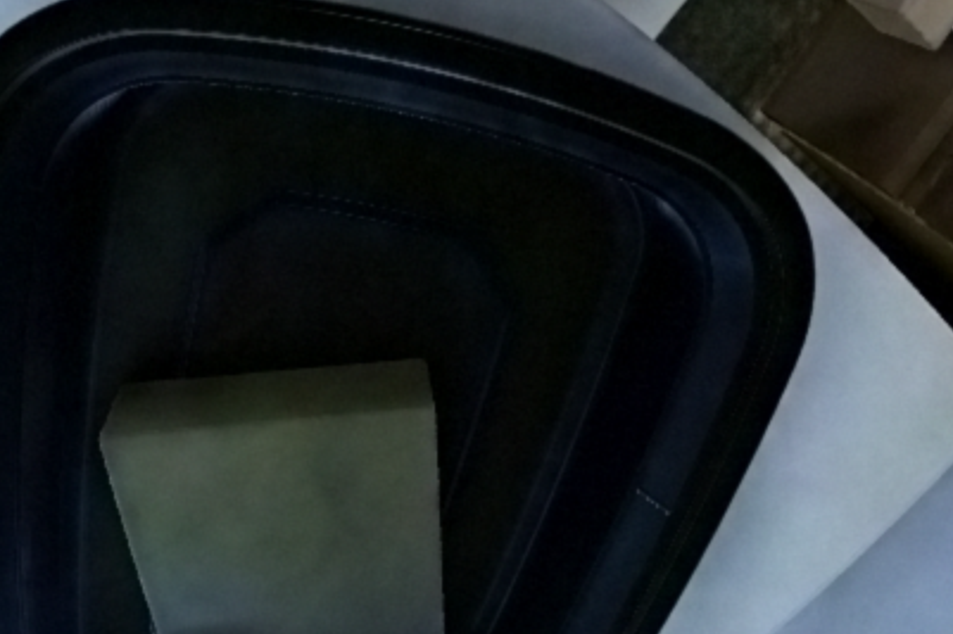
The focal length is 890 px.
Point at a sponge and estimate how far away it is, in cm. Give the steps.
Pixel: (336, 632)
Endpoints: (143, 585), (441, 560)
Size in the image = √((441 − 143)² + (585 − 560)²) = 299 px
Real size ≈ 6.6 cm
Depth = focal length × real size ÷ size in the image = 890 × 6.6 ÷ 299 = 19.6 cm
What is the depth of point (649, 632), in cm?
17.9
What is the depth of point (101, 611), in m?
0.231
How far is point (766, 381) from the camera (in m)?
0.146
